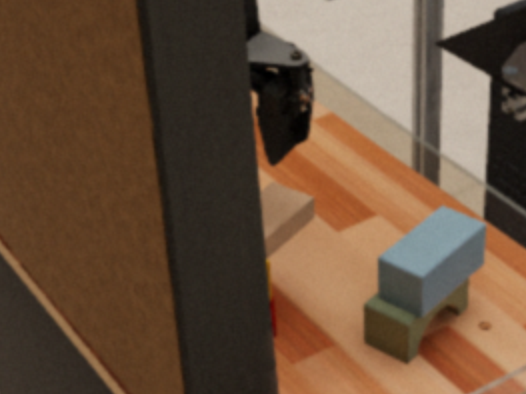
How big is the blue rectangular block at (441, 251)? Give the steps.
Real size ≈ 6.9 cm
Endpoints: (384, 301), (478, 220)
Size in pixels = √((478 - 384)² + (301 - 220)²) = 124 px
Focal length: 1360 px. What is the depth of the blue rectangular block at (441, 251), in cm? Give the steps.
Depth = focal length · real size / size in pixels = 1360 · 6.9 / 124 = 75.7 cm
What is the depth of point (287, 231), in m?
0.74
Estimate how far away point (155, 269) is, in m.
0.64
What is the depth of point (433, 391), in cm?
72.2
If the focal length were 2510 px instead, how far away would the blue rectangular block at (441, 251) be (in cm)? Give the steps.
Depth = focal length · real size / size in pixels = 2510 · 6.9 / 124 = 139.7 cm
